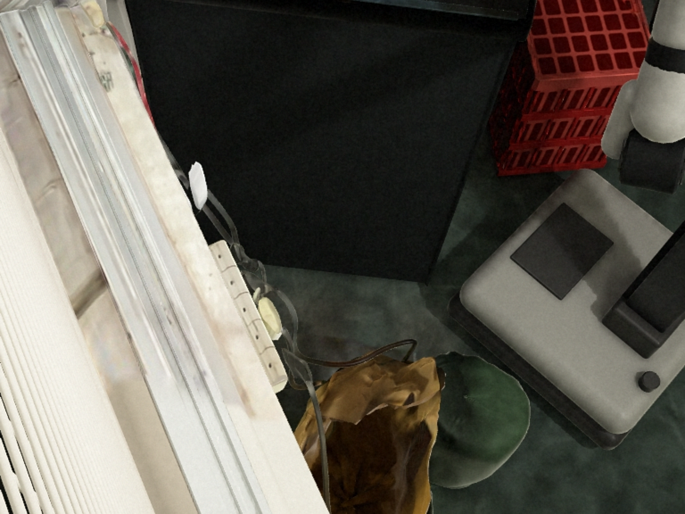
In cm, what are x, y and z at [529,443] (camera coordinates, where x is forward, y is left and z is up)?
(221.5, -42.7, -42.5)

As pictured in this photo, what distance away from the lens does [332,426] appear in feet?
5.759

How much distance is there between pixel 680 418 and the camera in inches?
89.07

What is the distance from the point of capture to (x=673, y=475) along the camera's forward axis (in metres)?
2.205

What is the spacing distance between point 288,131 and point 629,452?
43.63 inches

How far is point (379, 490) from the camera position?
1761mm

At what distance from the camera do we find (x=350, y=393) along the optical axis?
1.562 metres

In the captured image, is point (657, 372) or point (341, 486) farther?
point (657, 372)

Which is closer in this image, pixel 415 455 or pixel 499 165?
pixel 415 455

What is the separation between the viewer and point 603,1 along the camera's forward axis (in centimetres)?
223.0

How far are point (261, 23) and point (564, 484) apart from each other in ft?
4.164

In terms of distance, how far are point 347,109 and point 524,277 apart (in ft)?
2.255

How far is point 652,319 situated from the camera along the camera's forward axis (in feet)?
6.626

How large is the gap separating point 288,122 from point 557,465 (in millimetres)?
1026

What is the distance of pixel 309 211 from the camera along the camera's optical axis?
2.048m

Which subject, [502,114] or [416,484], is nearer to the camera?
[416,484]

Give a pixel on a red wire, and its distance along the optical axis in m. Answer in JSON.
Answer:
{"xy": [120, 38], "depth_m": 1.359}

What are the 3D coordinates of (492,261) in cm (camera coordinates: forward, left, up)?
(217.9, -33.8, -1.1)
